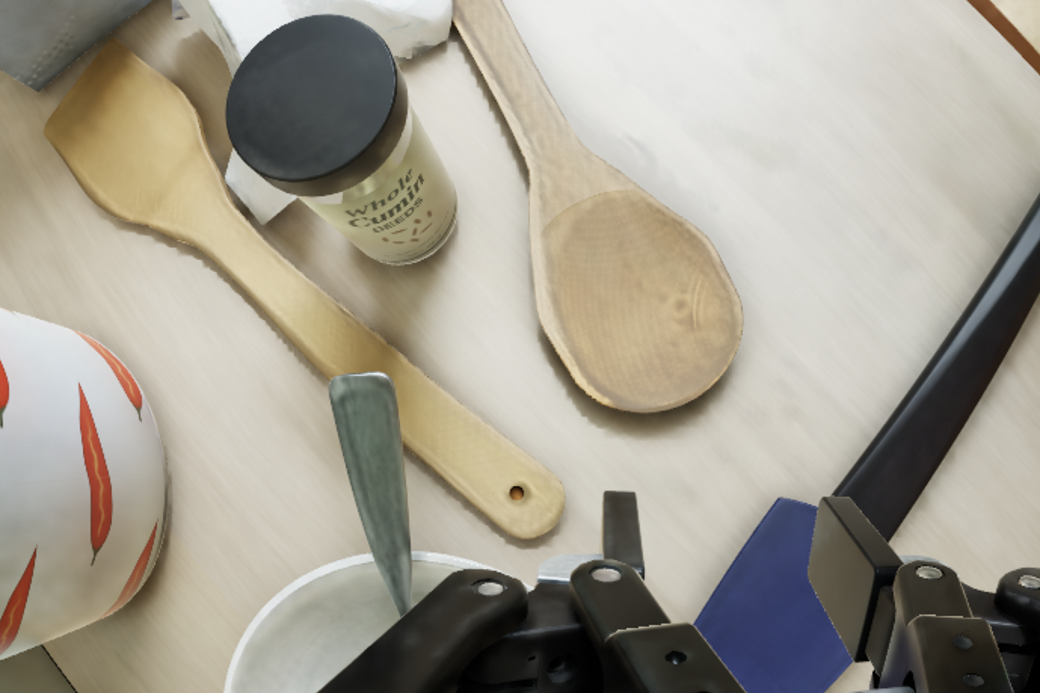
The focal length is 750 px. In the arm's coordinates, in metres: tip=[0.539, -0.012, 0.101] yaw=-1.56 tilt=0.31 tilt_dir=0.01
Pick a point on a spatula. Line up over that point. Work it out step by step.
Spatula: at (1019, 284)
Where the gripper would land: (667, 488)
Gap right in the image ≈ 0.144 m
Gap up in the image ≈ 0.084 m
Image right, in the arm's axes = (cos(yaw), sin(yaw)) = (cos(-1.56), sin(-1.56)) = (0.011, -1.000)
Image up, in the arm's axes = (-sin(yaw), cos(yaw)) = (1.000, 0.011)
Move = gap right · image right + gap up · image up = 0.144 · (0.011, -1.000) + 0.084 · (1.000, 0.011) = (0.086, -0.143) m
New position = tip + move = (0.539, -0.012) + (0.086, -0.143) = (0.625, -0.155) m
Distance to move = √(0.086² + (-0.143)²) = 0.167 m
Lined up already (within 0.02 m)? 0.167 ≥ 0.02, so no
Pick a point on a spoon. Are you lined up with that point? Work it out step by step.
Spoon: at (366, 402)
Where the gripper would land: (667, 488)
Gap right in the image ≈ -0.096 m
Gap up in the image ≈ 0.025 m
Image right, in the arm's axes = (cos(yaw), sin(yaw)) = (cos(-1.56), sin(-1.56)) = (0.011, -1.000)
Image up, in the arm's axes = (-sin(yaw), cos(yaw)) = (1.000, 0.011)
Move = gap right · image right + gap up · image up = -0.096 · (0.011, -1.000) + 0.025 · (1.000, 0.011) = (0.024, 0.096) m
New position = tip + move = (0.539, -0.012) + (0.024, 0.096) = (0.563, 0.084) m
Distance to move = √(0.024² + 0.096²) = 0.099 m
Lined up (within 0.02 m)? 0.099 ≥ 0.02, so no
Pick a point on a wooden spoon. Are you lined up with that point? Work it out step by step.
Wooden spoon: at (661, 348)
Where the gripper would land: (667, 488)
Gap right in the image ≈ -0.005 m
Gap up in the image ≈ 0.053 m
Image right, in the arm's axes = (cos(yaw), sin(yaw)) = (cos(-1.56), sin(-1.56)) = (0.011, -1.000)
Image up, in the arm's axes = (-sin(yaw), cos(yaw)) = (1.000, 0.011)
Move = gap right · image right + gap up · image up = -0.005 · (0.011, -1.000) + 0.053 · (1.000, 0.011) = (0.053, 0.006) m
New position = tip + move = (0.539, -0.012) + (0.053, 0.006) = (0.592, -0.006) m
Distance to move = √(0.053² + 0.006²) = 0.053 m
Lined up (within 0.02 m)? 0.053 ≥ 0.02, so no
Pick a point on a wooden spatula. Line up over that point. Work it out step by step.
Wooden spatula: at (118, 127)
Where the gripper would land: (667, 488)
Gap right in the image ≈ -0.257 m
Gap up in the image ≈ 0.140 m
Image right, in the arm's axes = (cos(yaw), sin(yaw)) = (cos(-1.56), sin(-1.56)) = (0.011, -1.000)
Image up, in the arm's axes = (-sin(yaw), cos(yaw)) = (1.000, 0.011)
Move = gap right · image right + gap up · image up = -0.257 · (0.011, -1.000) + 0.140 · (1.000, 0.011) = (0.137, 0.259) m
New position = tip + move = (0.539, -0.012) + (0.137, 0.259) = (0.676, 0.247) m
Distance to move = √(0.137² + 0.259²) = 0.293 m
Lined up already (within 0.02 m)? 0.293 ≥ 0.02, so no
